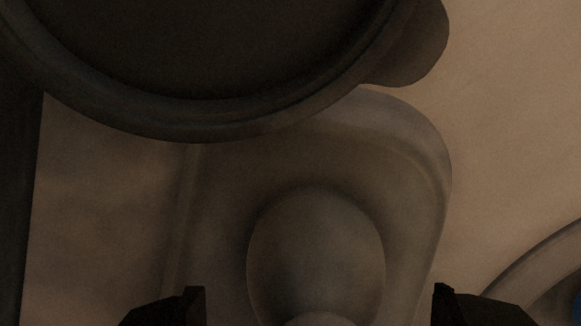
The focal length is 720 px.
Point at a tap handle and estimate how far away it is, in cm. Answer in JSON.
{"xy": [325, 280], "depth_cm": 12.7}
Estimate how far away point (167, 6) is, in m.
0.103
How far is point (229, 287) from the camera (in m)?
0.160
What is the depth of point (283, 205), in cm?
14.5
